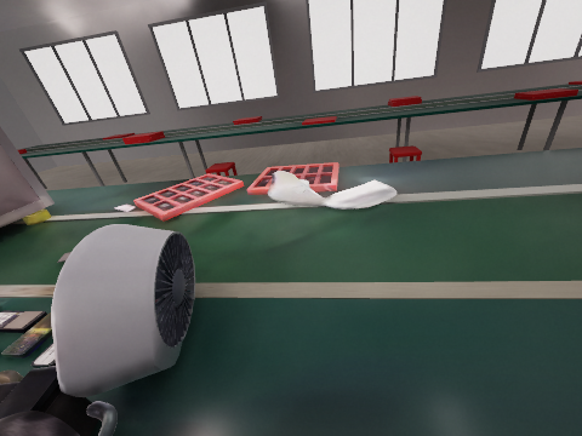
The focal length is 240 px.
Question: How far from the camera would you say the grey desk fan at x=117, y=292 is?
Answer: 320 millimeters

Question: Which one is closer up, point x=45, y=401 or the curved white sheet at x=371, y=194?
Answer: point x=45, y=401

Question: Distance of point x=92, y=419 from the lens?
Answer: 353 millimeters

